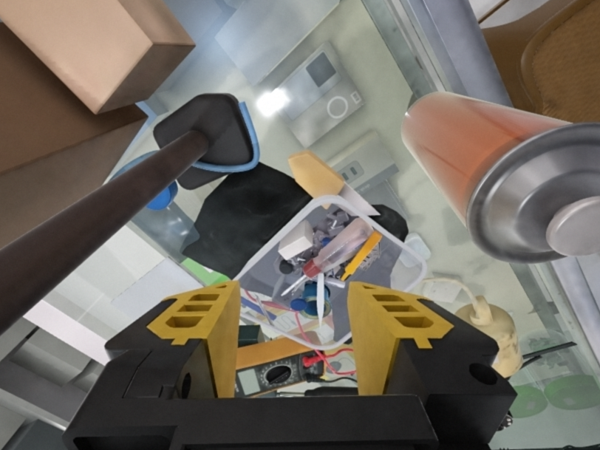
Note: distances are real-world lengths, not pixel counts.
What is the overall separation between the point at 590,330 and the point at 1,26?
0.67 meters

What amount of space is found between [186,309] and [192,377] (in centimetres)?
3.9

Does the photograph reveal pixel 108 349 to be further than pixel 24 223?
No

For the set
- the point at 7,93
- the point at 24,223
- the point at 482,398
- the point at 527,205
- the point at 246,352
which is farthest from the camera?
the point at 246,352

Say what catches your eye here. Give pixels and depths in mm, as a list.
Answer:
- pale pink screwdriver handle [338,250]: 289 mm
- silver domed lid [557,198]: 119 mm

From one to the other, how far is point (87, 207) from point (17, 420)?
6.353 feet

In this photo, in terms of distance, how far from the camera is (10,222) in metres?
0.19

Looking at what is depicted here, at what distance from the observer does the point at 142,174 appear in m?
0.17

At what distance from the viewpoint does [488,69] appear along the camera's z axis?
0.25 meters

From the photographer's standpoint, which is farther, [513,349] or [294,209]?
[513,349]

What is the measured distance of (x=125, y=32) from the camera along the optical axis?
0.583 feet

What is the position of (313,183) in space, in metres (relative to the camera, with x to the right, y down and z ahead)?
(0.011, -0.038, 0.281)

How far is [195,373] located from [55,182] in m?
0.22

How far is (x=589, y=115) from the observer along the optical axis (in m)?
0.60

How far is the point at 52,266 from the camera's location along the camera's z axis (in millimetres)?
107

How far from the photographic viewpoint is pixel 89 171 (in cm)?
24.9

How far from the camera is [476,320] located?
334mm

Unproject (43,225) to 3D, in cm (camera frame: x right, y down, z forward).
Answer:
(-10.8, 0.1, 11.5)
